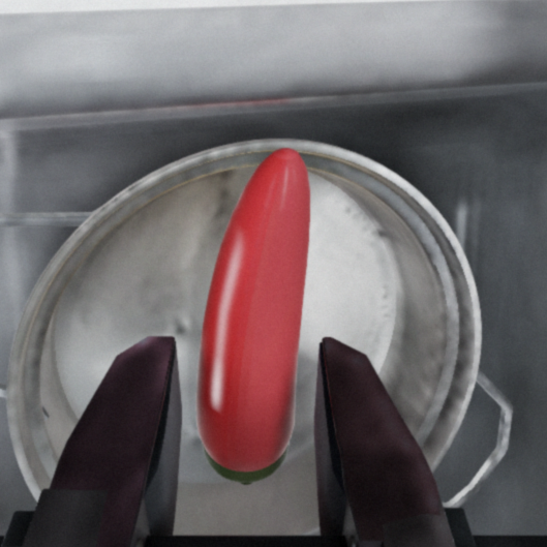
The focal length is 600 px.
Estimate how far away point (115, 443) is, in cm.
9.6
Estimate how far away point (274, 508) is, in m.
0.149
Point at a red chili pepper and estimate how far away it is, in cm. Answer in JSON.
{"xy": [251, 351], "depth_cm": 11.5}
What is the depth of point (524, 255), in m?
0.162
